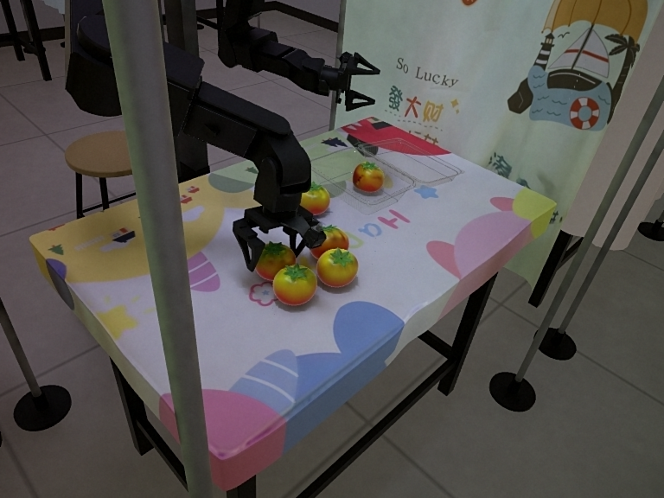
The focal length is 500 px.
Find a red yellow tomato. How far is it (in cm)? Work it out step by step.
Location: (334, 262)
Opposite edges: (319, 258), (355, 276)
Apparent span = sqrt((355 - 319)^2 + (276 - 258)^2) = 40 px
Physical span: about 7.2 cm
Depth = focal length * physical span / apparent span = 500 * 7.2 / 40 = 90.0 cm
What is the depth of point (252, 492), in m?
0.90
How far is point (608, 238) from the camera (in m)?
1.56
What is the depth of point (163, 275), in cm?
29.1
